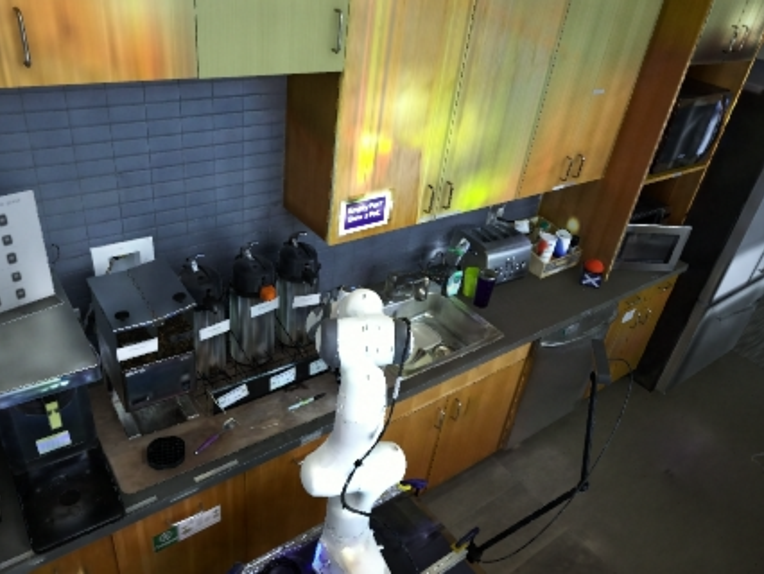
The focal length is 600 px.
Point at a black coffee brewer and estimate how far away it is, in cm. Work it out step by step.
Position in the image: (67, 503)
Edges: (9, 323), (96, 530)
Span in pixels = √((96 − 9)² + (530 − 323)²) = 225 px
True span ≈ 56.3 cm
Distance = focal length × true span ÷ span in pixels = 600 × 56.3 ÷ 225 = 150.1 cm
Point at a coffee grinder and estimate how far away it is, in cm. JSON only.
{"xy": [131, 393], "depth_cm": 166.0}
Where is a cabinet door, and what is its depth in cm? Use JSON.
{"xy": [569, 85], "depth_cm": 228.1}
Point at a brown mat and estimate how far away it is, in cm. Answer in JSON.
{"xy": [124, 461], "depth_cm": 169.2}
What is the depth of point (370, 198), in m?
1.936
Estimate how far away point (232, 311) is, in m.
1.970
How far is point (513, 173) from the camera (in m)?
2.348
